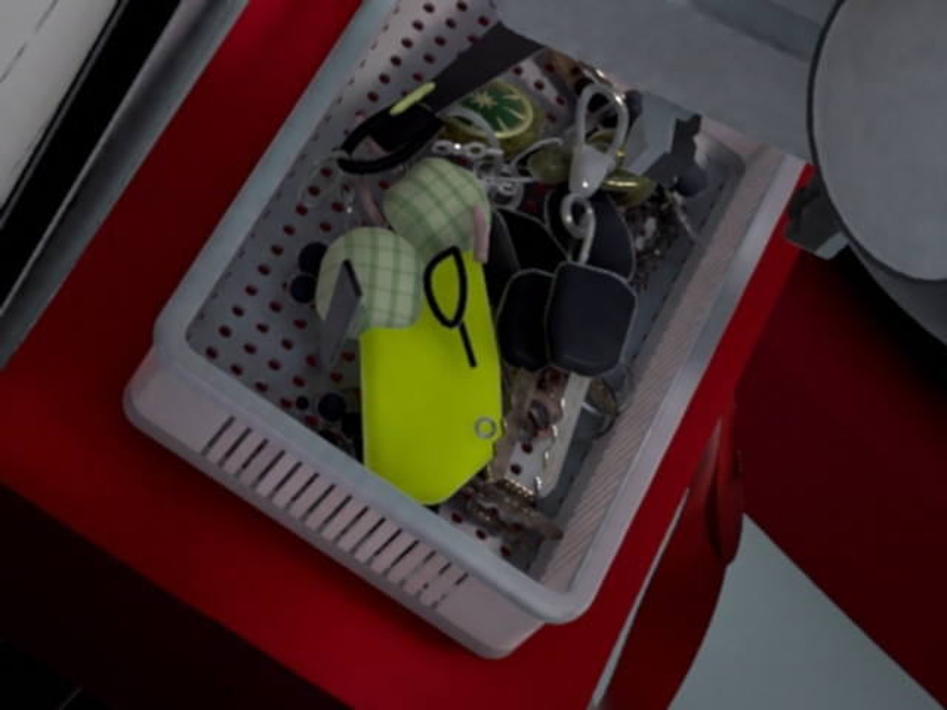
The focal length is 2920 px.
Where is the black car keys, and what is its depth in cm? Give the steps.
Pixel: (565, 323)
Endpoints: (516, 273), (634, 313)
Apparent size = √((634 - 516)² + (313 - 273)²) = 125 px
True size ≈ 3.9 cm
Depth = focal length · true size / apparent size = 2920 · 3.9 / 125 = 91.1 cm
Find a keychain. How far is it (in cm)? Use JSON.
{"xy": [415, 441], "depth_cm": 87.5}
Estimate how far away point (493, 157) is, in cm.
94.5
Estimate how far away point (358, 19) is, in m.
0.921
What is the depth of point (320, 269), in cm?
90.0
